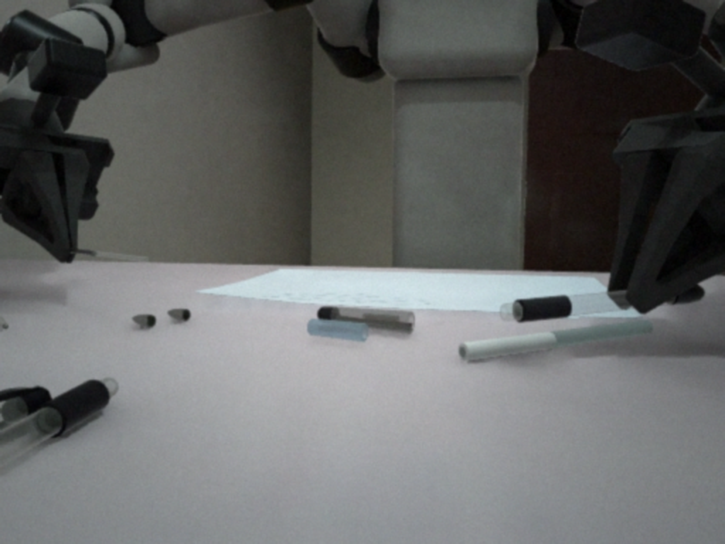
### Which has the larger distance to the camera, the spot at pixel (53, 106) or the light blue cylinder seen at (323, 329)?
The spot at pixel (53, 106)

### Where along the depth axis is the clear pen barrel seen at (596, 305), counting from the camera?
Approximately 322 mm

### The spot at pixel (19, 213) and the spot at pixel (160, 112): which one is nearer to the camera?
The spot at pixel (19, 213)

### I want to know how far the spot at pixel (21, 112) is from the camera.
Approximately 512 mm

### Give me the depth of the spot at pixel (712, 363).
Approximately 316 mm

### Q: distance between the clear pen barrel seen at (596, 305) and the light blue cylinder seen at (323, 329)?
Approximately 141 mm

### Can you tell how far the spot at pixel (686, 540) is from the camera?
Approximately 156 mm

